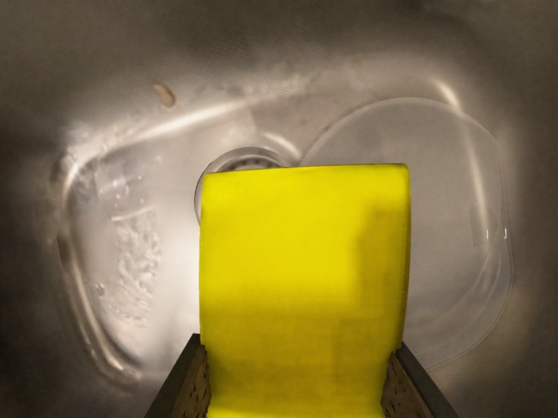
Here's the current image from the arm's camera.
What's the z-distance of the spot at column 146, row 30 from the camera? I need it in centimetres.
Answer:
~10.8 cm
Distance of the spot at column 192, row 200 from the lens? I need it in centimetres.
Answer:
~19.8 cm
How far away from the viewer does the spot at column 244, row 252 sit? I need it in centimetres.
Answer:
~8.1 cm
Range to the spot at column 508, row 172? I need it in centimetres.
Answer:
~15.0 cm
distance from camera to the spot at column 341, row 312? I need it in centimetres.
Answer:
~7.8 cm
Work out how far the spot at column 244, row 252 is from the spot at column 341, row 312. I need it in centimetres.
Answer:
~3.7 cm
